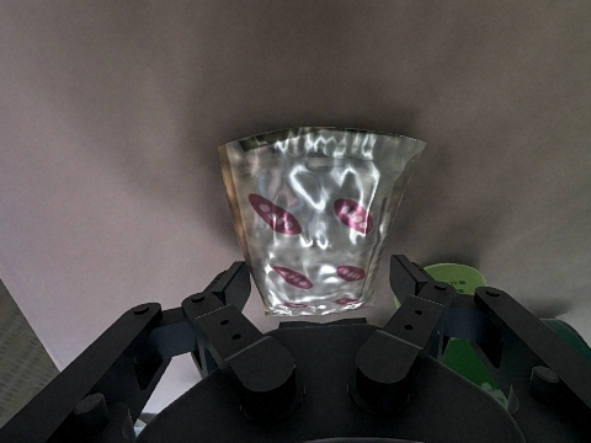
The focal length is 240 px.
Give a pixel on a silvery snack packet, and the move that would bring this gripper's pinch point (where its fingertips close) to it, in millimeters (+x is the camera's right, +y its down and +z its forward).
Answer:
[298,206], offset (-15, -36, -52)

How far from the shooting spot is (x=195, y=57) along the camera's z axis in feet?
0.27

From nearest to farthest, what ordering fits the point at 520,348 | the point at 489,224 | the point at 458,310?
the point at 520,348, the point at 458,310, the point at 489,224

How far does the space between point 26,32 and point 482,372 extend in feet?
0.73

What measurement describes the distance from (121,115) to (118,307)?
0.567 feet

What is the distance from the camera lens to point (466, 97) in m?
0.08

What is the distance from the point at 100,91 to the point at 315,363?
114mm

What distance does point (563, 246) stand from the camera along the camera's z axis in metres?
0.14

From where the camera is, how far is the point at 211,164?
11.2 cm

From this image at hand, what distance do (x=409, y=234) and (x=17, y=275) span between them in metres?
0.25

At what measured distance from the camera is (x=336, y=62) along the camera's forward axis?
3.14 inches

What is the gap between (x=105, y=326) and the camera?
0.790 feet

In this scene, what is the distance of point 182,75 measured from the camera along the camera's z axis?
3.44 inches

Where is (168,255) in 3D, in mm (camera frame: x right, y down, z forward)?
(-75, 21, 161)

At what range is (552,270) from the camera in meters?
0.16

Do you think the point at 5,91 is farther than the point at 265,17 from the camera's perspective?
Yes

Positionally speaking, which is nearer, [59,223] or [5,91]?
[5,91]

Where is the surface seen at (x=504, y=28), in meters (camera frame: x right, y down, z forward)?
(0.069, -0.063, 0.068)
